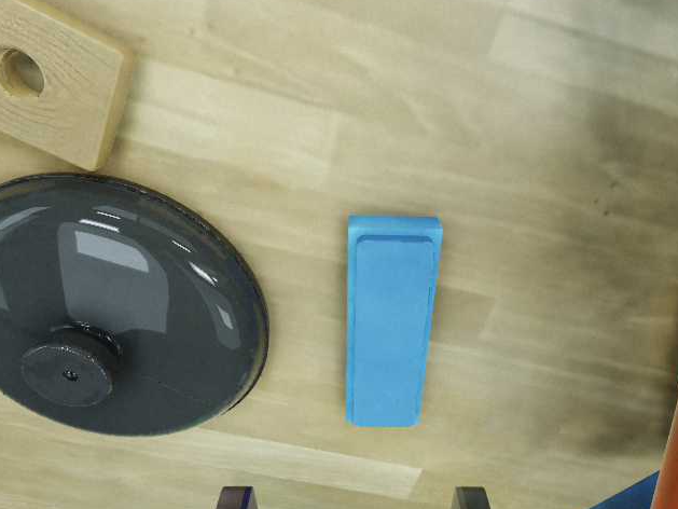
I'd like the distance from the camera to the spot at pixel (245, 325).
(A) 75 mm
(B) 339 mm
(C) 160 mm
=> (C)
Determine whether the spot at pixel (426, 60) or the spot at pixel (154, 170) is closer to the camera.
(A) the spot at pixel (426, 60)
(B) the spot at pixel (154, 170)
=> (A)
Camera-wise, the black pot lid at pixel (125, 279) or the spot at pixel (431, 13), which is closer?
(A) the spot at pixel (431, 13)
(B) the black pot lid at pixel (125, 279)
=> (A)
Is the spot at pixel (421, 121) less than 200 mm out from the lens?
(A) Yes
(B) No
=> (A)
